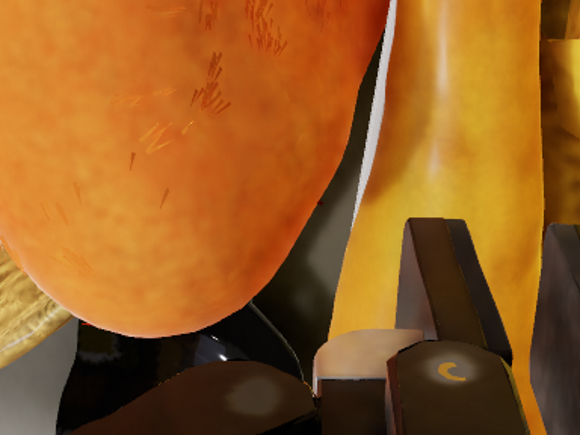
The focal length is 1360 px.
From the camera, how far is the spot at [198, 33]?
17.6 cm
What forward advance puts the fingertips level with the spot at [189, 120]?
1.3 cm
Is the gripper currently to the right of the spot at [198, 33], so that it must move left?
yes
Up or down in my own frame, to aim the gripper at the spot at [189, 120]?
up
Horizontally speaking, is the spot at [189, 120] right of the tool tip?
no
